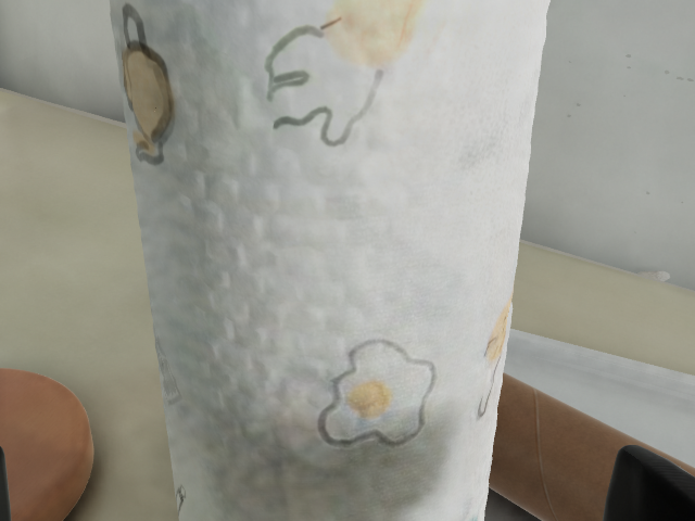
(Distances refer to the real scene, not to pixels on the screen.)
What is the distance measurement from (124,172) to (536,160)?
0.385m

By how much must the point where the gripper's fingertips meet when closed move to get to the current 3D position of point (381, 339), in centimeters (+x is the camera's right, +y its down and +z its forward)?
(1.1, -2.6, 0.6)

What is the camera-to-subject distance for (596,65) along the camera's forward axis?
493 millimetres

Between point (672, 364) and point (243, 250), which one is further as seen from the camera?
point (672, 364)

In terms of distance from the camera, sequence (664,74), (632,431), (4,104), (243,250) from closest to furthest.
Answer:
(243,250), (632,431), (664,74), (4,104)

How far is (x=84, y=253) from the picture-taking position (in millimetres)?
539

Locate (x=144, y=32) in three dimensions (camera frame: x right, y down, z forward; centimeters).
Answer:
(-3.2, -3.6, 11.3)

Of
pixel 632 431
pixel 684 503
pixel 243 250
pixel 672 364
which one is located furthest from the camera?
pixel 672 364

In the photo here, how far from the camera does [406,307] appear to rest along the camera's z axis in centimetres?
12.5

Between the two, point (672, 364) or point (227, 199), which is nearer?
point (227, 199)

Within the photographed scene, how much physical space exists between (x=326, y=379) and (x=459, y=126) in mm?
50

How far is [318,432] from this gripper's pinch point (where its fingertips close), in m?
0.016

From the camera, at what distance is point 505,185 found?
12.8cm

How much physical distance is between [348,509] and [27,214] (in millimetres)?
533

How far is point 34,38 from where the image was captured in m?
0.841

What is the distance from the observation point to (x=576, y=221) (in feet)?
1.786

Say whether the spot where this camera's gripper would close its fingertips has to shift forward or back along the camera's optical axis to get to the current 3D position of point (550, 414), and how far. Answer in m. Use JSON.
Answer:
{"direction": "forward", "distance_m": 0.185}

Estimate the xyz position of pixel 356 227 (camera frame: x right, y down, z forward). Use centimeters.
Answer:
(0.1, -0.5, 11.6)

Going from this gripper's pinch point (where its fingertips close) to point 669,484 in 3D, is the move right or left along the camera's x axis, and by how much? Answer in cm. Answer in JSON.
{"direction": "right", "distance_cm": 5.2}

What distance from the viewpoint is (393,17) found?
0.102 metres

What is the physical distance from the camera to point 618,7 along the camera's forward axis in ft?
1.546

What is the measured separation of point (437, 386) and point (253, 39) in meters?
0.072

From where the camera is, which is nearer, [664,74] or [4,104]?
[664,74]

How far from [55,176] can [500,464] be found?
525 mm

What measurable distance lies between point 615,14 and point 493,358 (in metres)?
0.402

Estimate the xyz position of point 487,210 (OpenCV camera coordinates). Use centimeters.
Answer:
(2.5, -0.9, 12.6)

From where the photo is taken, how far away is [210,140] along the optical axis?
0.371ft
